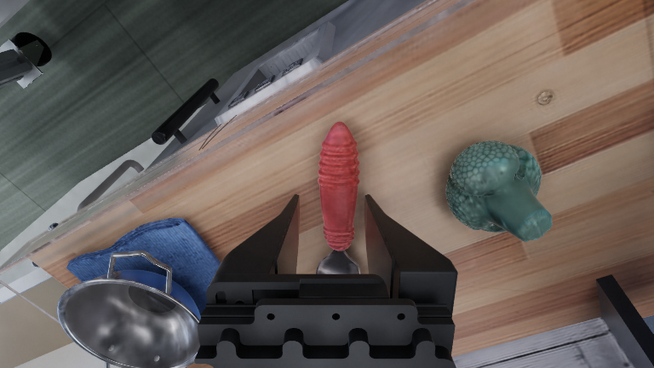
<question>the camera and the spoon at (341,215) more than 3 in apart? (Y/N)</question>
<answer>Y</answer>
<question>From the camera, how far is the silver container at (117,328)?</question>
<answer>10.8 in</answer>
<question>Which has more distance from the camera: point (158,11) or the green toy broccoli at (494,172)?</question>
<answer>point (158,11)</answer>
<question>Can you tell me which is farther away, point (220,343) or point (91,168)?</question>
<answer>point (91,168)</answer>
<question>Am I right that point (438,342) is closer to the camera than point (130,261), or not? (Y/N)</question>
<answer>Y</answer>
